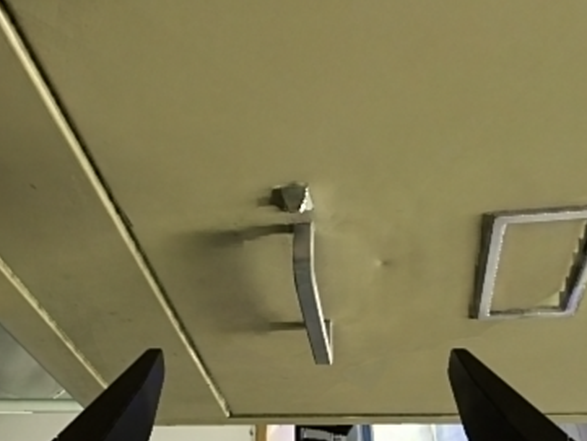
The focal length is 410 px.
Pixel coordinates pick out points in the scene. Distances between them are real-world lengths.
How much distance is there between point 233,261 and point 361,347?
0.375ft

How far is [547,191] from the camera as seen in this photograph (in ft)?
0.62

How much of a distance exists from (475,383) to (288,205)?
0.350 ft

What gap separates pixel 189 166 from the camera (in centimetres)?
19.1

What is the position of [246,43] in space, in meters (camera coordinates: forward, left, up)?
(0.146, 0.018, 0.069)

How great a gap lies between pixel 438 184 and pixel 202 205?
0.11m

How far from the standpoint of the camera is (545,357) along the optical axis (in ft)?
0.95

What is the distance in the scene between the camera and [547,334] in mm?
271

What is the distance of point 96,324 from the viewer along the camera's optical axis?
0.29 m

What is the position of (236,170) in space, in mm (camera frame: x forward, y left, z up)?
(191, 27, 26)

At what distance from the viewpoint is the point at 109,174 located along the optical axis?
0.648ft

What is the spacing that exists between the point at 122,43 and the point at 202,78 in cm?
3.3

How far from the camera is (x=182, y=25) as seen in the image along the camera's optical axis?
142 millimetres

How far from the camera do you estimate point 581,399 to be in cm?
32.8

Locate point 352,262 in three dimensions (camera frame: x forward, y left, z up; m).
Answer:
(0.234, -0.032, -0.019)

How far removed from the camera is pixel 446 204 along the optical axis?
0.20 m
